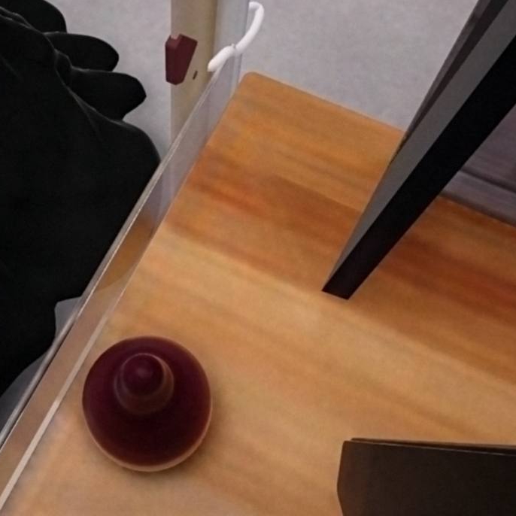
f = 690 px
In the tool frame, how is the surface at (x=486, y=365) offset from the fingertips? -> right: 3.4 inches, down: 1.0 inches and forward: 2.4 inches
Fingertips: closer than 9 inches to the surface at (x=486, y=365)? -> yes
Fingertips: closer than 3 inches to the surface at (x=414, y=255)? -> no
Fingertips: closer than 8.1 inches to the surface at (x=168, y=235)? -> yes
